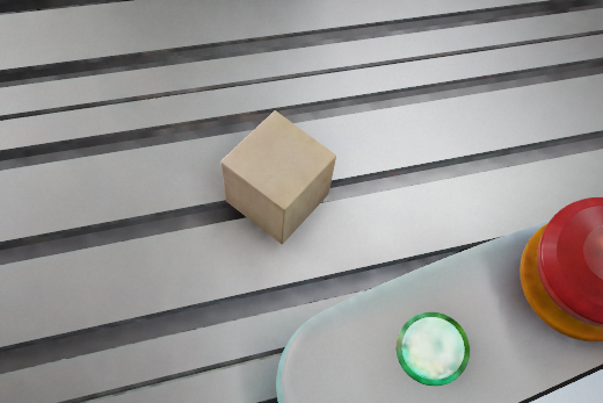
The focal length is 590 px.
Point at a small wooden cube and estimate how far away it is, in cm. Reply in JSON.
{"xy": [273, 157], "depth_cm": 21.0}
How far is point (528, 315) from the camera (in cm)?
18.5
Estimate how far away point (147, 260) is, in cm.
22.1
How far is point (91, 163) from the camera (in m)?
0.235
